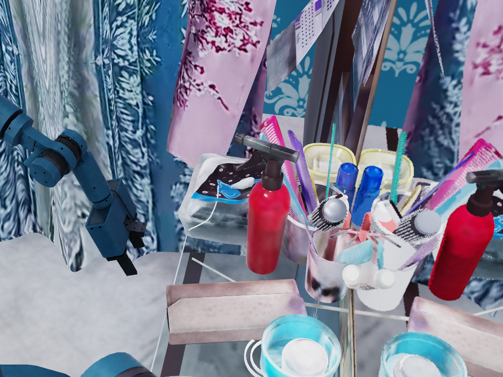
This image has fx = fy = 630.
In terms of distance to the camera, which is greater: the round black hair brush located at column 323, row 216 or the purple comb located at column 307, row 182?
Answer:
The purple comb.
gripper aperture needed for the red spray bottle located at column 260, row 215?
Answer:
Roughly 52 millimeters.
